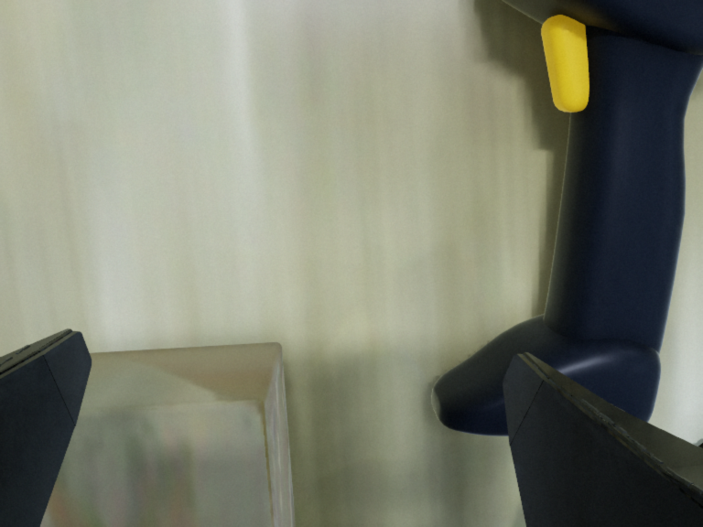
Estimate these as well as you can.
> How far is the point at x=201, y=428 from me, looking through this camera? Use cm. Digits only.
19.8
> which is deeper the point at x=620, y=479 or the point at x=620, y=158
point at x=620, y=158
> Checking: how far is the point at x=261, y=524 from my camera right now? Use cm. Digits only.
20.3
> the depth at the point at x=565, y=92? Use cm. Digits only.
21.0
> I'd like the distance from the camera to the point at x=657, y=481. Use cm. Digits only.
8.9
